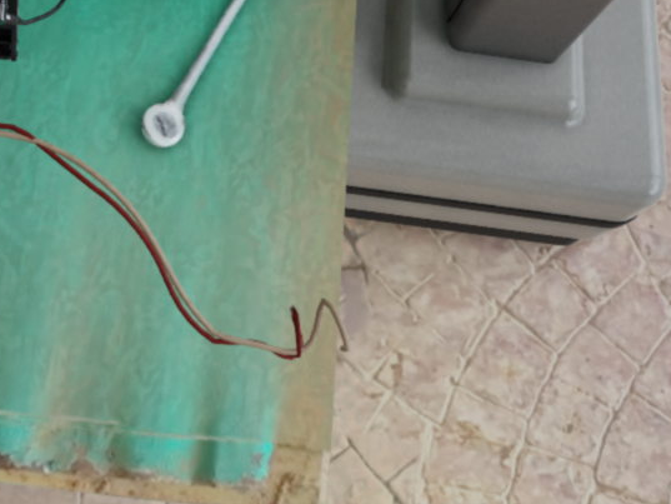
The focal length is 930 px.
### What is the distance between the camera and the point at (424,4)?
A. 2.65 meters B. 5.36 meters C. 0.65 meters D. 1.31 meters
D

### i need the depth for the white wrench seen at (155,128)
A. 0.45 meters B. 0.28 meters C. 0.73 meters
C

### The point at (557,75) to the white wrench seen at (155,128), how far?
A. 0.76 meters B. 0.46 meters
A

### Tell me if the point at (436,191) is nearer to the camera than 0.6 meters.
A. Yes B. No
B

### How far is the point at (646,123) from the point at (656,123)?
0.02 meters.

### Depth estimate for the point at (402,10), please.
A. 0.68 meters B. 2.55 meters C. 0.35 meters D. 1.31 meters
D

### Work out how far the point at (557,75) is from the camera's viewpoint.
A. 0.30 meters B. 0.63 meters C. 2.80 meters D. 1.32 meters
D

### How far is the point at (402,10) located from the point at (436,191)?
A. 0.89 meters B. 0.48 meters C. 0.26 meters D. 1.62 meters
C

